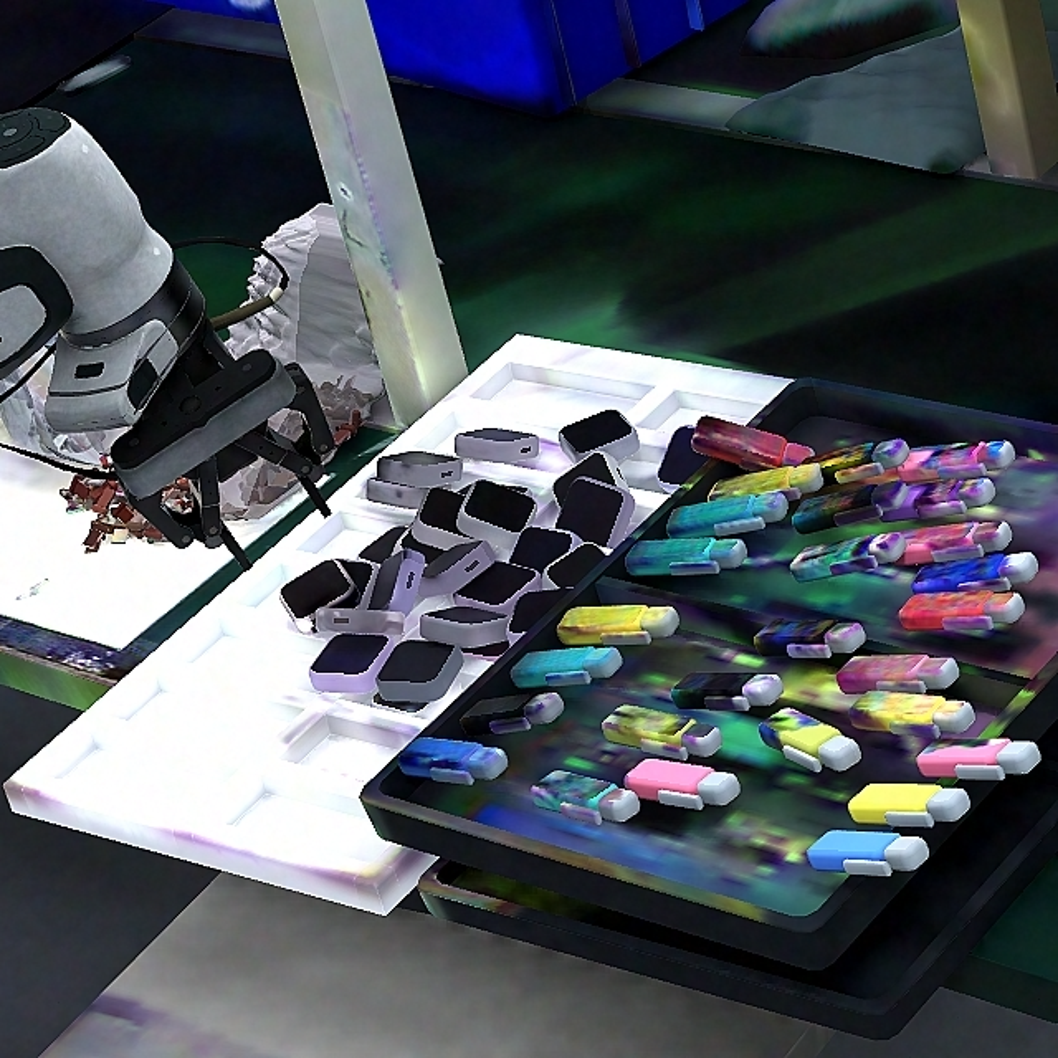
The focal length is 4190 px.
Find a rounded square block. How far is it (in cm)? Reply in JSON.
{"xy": [425, 668], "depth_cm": 268.1}
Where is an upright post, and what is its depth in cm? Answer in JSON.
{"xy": [346, 93], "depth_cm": 288.0}
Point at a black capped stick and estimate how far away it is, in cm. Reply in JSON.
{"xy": [478, 718], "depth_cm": 250.1}
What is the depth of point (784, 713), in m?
2.401
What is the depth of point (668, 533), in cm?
264.0
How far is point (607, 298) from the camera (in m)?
3.141
